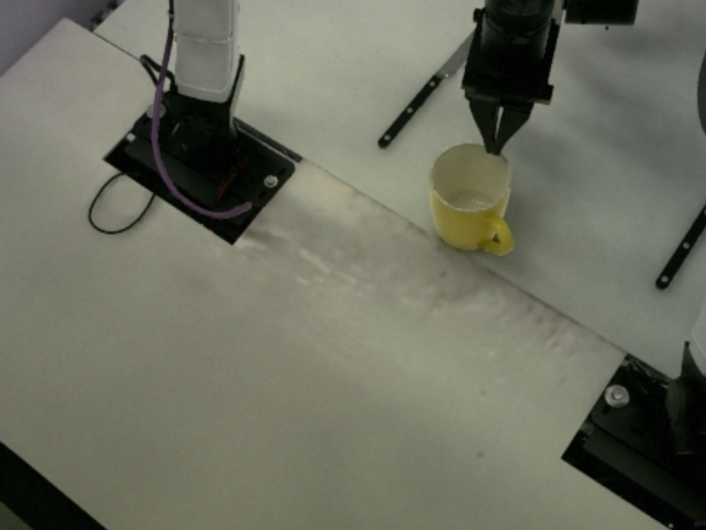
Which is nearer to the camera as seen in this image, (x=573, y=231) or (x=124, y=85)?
(x=573, y=231)

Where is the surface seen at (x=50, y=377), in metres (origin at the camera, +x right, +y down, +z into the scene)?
(-0.312, 0.116, 0.898)

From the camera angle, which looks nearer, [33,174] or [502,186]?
[502,186]

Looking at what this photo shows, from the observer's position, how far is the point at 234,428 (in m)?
0.859

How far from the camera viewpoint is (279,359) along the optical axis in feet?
2.910

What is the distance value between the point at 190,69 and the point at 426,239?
0.304m

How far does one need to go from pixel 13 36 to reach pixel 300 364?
0.564 m

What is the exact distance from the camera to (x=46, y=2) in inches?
42.83

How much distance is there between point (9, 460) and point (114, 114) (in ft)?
1.353

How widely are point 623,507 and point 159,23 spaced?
31.06 inches

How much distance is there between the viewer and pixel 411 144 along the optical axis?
3.263 feet

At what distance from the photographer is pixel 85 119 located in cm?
103.9

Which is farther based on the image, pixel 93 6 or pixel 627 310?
pixel 93 6

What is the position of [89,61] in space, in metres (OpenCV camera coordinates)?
(-0.328, -0.254, 1.078)

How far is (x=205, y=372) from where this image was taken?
34.92 inches

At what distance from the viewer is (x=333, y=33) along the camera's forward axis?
1.074 meters

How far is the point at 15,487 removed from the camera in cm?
90.3
